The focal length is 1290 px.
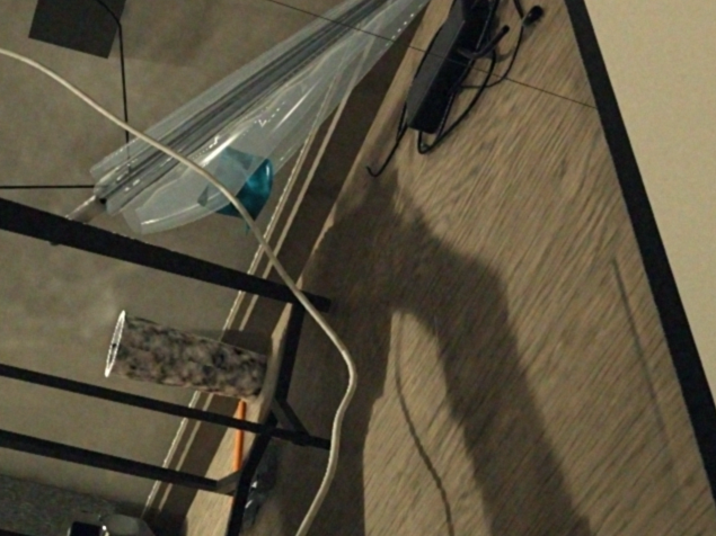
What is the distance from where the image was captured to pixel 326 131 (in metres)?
1.529

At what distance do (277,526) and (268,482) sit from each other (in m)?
0.071

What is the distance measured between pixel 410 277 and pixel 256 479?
422 mm

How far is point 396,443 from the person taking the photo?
1133 millimetres

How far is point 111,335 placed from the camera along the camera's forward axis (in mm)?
1747

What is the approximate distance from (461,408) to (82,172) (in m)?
0.735

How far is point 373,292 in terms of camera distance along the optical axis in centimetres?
132.5

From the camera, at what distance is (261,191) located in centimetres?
142.2

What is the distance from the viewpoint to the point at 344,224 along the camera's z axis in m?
1.518

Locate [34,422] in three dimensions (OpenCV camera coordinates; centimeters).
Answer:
(-46.1, 22.1, 185.6)

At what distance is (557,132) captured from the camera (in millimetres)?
966

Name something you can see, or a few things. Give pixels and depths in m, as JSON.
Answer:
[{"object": "black power adapter", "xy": [469, 37], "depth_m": 1.180}, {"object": "cup", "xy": [164, 356], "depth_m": 1.666}]

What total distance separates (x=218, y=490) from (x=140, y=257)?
34.3 cm

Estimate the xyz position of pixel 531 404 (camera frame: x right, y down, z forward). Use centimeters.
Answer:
(11.9, 9.4, 88.2)

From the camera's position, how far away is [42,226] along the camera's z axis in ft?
4.586

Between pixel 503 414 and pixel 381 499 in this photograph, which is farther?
pixel 381 499

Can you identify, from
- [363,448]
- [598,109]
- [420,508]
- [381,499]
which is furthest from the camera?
[363,448]

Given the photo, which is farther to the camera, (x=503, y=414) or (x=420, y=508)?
(x=420, y=508)
